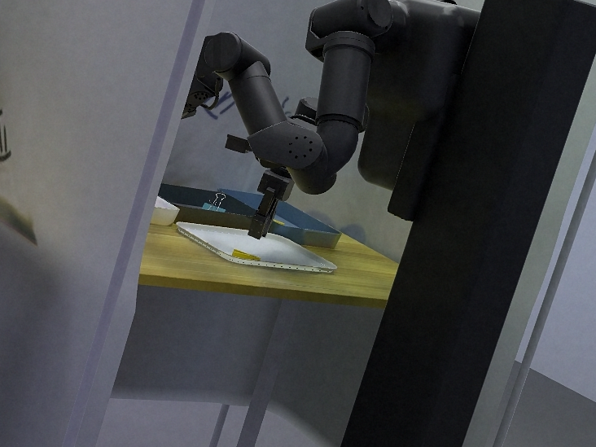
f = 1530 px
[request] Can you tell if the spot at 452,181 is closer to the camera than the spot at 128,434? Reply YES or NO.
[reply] YES.
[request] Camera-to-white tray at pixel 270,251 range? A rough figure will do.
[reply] 3.2 meters.
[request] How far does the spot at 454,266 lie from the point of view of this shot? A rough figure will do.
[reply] 2.8 meters.
